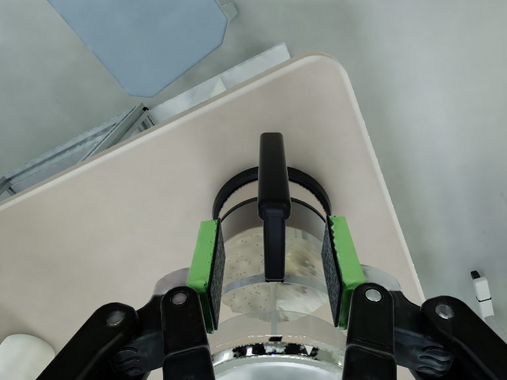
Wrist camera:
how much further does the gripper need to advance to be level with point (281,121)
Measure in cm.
approximately 13.6 cm
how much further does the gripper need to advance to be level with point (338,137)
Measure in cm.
approximately 13.6 cm
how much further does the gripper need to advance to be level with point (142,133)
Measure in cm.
approximately 14.7 cm
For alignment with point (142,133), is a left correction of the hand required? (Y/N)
Y
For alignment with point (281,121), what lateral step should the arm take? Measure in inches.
0.4 in to the right
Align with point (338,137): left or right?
right
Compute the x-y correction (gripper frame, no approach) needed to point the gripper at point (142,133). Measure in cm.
10.2 cm to the left, 1.4 cm down
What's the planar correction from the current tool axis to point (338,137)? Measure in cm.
5.5 cm to the right, 1.1 cm down
